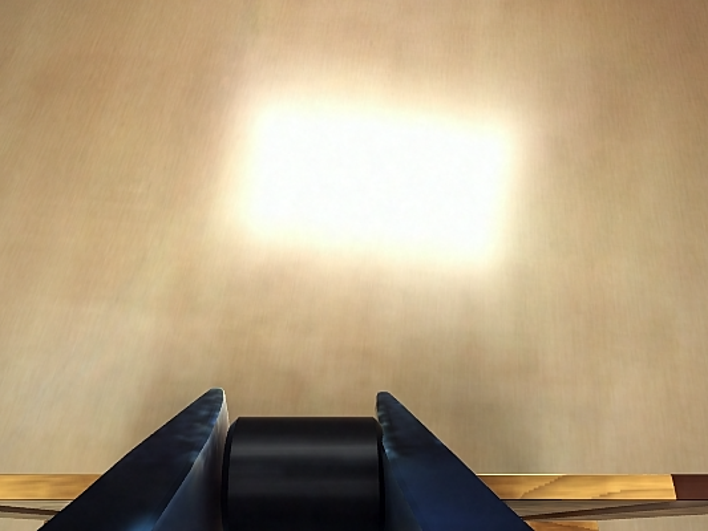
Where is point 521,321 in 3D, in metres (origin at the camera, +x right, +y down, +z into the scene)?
(0.089, 0.030, 0.325)

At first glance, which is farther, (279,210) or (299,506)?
(279,210)

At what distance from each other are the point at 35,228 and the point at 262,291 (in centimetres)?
14.0

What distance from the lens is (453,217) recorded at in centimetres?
35.3

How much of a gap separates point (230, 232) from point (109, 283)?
0.237ft

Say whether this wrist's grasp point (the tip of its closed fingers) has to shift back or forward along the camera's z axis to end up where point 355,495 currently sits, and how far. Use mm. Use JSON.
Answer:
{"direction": "back", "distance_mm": 21}

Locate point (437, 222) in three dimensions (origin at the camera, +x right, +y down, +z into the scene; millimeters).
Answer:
(49, -25, 351)

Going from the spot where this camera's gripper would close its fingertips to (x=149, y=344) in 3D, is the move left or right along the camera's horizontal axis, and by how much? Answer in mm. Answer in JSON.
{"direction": "left", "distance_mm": 101}

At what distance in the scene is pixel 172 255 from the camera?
33.5cm

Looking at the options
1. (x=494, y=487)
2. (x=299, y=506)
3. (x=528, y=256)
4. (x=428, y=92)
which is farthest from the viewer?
(x=428, y=92)

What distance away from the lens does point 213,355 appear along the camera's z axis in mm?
310

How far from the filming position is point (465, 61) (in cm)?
41.0

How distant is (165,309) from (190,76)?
16.9 centimetres

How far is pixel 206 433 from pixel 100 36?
1.356 ft

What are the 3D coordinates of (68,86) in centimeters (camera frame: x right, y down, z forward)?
(-18.9, -11.8, 38.8)

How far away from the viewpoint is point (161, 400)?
0.977 ft

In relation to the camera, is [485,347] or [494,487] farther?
[485,347]

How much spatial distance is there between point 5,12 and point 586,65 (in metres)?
0.408

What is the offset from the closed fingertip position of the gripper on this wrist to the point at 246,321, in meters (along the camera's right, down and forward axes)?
(-0.051, 0.005, 0.227)

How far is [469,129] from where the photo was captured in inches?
15.09

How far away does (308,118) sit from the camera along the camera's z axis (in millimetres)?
383

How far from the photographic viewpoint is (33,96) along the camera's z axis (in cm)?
38.4

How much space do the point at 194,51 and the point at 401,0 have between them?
0.502ft

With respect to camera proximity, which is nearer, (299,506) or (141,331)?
(299,506)

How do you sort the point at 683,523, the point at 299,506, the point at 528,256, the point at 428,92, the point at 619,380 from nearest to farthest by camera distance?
the point at 299,506, the point at 683,523, the point at 619,380, the point at 528,256, the point at 428,92

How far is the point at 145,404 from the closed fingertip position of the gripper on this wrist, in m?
0.231

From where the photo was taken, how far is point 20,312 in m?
0.316
